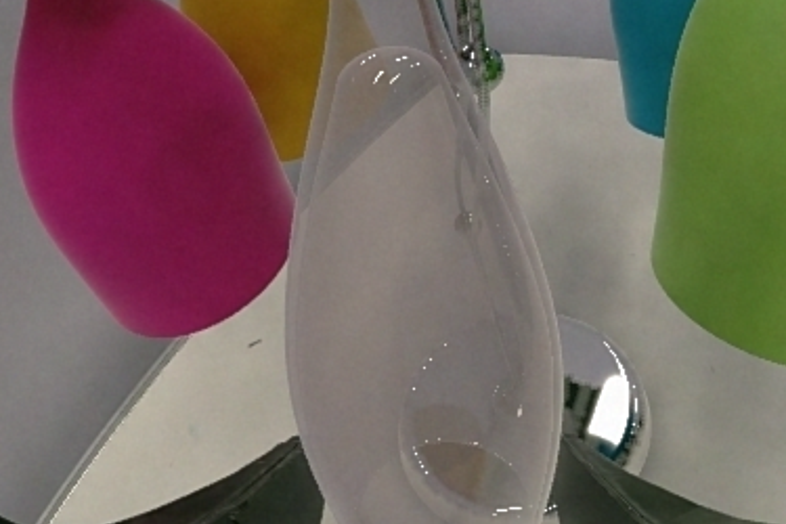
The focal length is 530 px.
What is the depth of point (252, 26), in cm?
16.6
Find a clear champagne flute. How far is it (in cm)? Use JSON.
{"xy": [441, 401], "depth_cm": 7.1}
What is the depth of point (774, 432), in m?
0.273
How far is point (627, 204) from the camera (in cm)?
43.0
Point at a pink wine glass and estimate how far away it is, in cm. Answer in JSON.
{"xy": [110, 93], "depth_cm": 9.9}
